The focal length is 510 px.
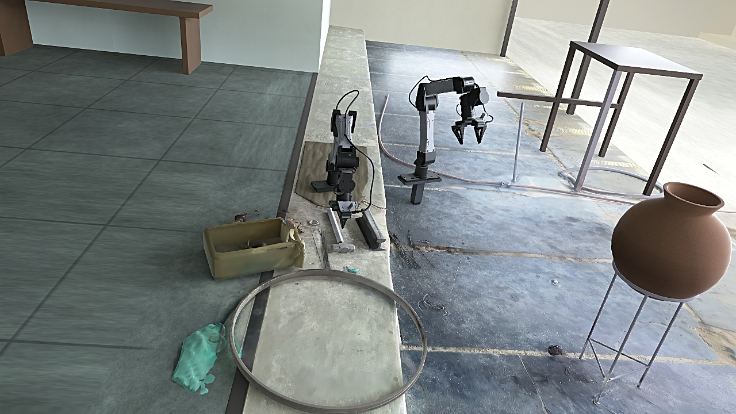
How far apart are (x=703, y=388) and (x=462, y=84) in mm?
1391

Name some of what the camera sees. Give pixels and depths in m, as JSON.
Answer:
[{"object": "grey metal bar", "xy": [369, 230], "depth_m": 2.039}, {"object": "sledgehammer", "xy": [346, 247], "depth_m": 1.880}]

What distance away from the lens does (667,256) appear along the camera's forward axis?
1260mm

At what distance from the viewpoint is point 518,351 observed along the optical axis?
1.71 metres

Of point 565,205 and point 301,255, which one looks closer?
point 301,255

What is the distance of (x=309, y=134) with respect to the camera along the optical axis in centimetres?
289.2

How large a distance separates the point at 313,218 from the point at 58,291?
923 millimetres

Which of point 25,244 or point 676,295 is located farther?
point 25,244

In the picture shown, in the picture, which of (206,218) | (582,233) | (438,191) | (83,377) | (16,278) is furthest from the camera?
(438,191)

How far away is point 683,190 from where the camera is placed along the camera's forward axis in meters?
1.36

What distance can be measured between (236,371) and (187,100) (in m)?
2.28

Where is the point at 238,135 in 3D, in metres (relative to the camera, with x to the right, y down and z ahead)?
(-0.707, -0.392, 2.771)

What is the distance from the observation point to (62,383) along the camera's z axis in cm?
124.5

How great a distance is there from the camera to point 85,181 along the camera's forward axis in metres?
2.14

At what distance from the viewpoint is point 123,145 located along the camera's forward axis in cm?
249.7

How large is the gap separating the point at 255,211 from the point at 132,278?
1.895 ft

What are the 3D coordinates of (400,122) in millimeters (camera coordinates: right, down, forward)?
(235, -614, 3663)

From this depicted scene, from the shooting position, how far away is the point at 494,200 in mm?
2702
